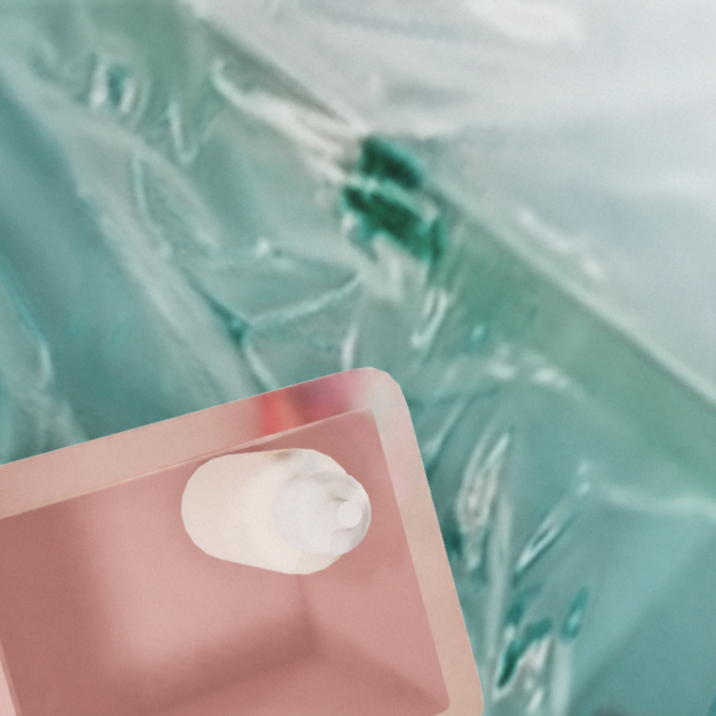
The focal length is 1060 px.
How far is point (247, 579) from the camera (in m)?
0.362
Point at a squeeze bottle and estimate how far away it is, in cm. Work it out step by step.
Location: (311, 503)
Endpoints: (276, 450), (276, 571)
Size in pixels = 571 - 450 = 121 px
Real size ≈ 3.4 cm
Depth = focal length · real size / size in pixels = 1060 · 3.4 / 121 = 29.8 cm
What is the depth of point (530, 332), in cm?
40.8
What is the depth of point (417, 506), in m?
0.294
